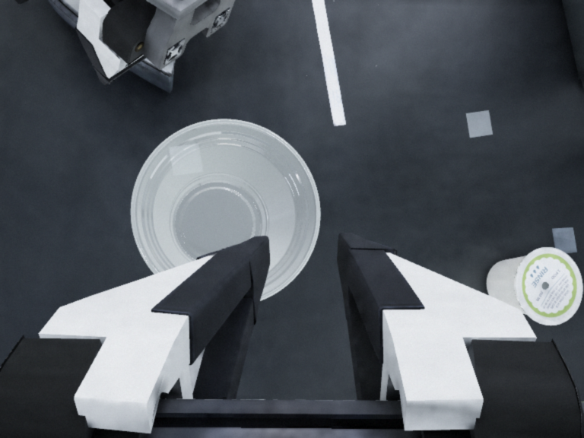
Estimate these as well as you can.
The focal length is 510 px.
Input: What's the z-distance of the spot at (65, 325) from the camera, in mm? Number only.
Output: 89
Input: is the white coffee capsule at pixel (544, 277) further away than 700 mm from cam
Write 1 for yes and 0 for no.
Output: 0
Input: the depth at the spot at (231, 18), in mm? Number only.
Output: 343
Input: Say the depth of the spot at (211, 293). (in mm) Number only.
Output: 103
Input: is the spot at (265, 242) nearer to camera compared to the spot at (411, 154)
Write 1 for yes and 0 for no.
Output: 1
